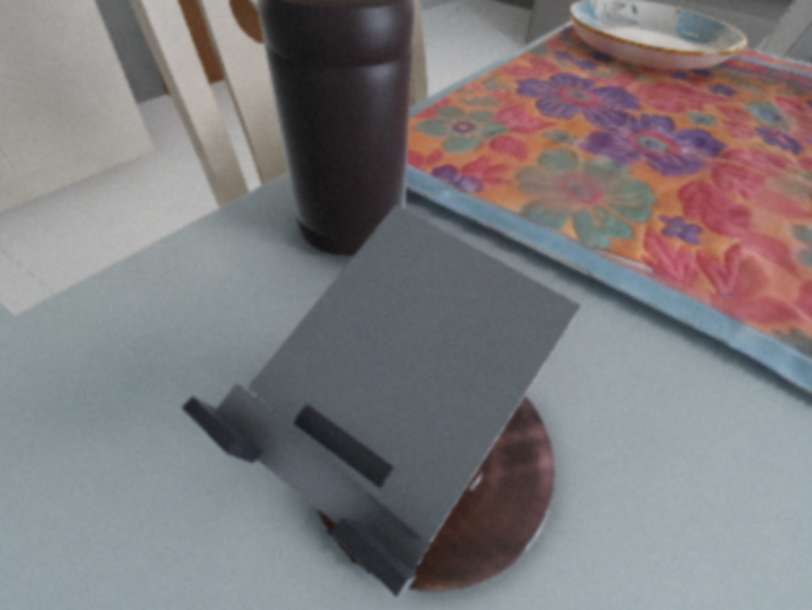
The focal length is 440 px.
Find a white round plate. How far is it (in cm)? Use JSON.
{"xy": [612, 20], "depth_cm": 59.5}
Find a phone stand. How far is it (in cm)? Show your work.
Pixel: (450, 338)
Edges: (319, 519), (529, 276)
Apparent size = √((529 − 319)² + (519 − 276)²) = 321 px
Actual size ≈ 9.0 cm
Distance = focal length × actual size / apparent size = 440 × 9.0 / 321 = 12.3 cm
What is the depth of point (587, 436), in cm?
19.2
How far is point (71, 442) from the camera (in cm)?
17.3
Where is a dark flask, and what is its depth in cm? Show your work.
Pixel: (328, 150)
Edges: (286, 162), (407, 165)
Apparent size = √((407 − 286)² + (165 − 162)²) = 121 px
Actual size ≈ 6.1 cm
Distance = focal length × actual size / apparent size = 440 × 6.1 / 121 = 22.2 cm
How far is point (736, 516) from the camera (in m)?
0.174
